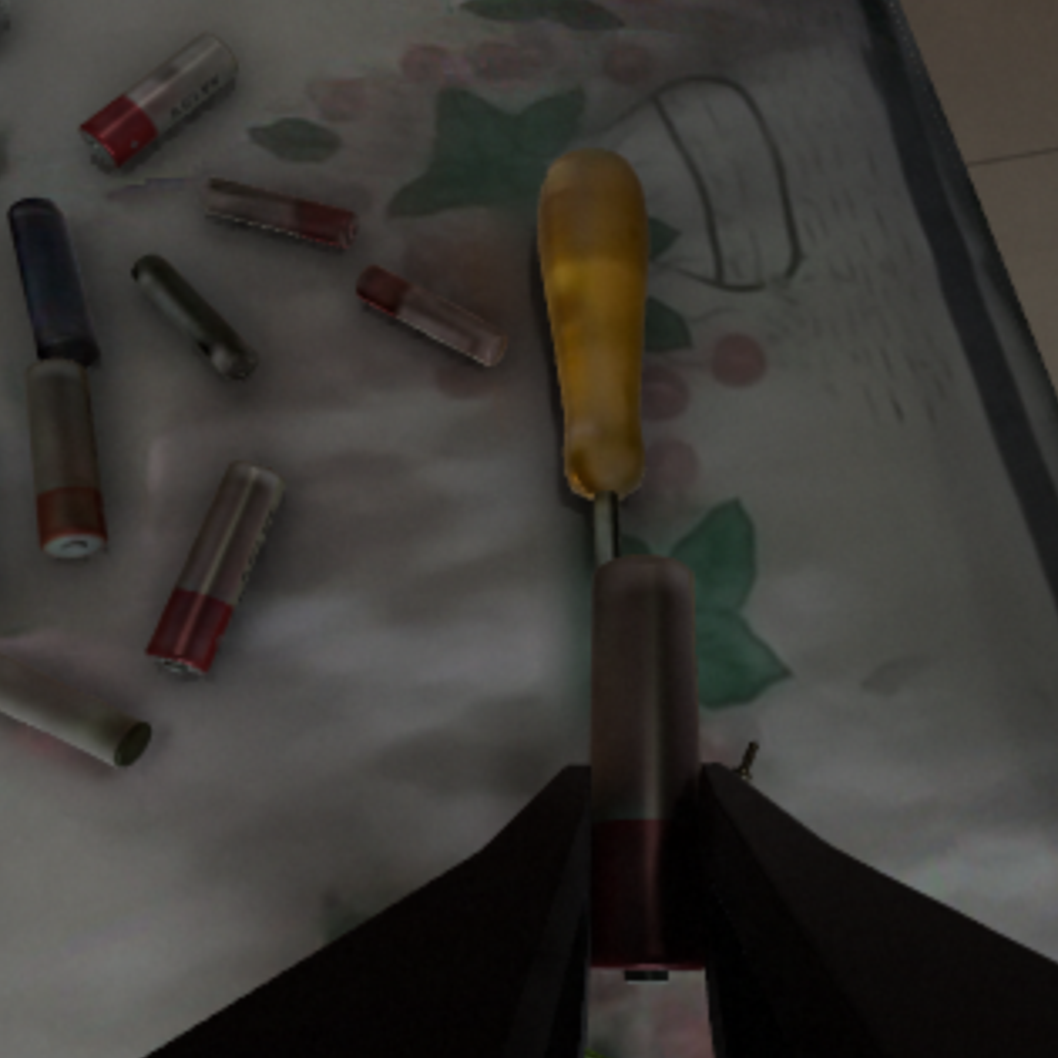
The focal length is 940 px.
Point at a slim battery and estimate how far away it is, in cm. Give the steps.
Pixel: (307, 219)
Edge pixels: (198, 191), (358, 231)
Size in the image = sqrt((358 - 198)**2 + (231 - 191)**2) = 165 px
Real size ~ 4.6 cm
Distance = focal length * real size / size in the image = 940 * 4.6 / 165 = 26.2 cm
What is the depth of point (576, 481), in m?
0.226
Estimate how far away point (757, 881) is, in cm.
7.3
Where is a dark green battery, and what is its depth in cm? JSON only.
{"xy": [219, 330], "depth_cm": 24.2}
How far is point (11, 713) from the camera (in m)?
0.203
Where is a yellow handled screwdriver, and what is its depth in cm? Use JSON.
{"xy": [586, 303], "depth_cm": 23.4}
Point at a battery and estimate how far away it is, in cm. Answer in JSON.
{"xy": [78, 481], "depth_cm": 22.1}
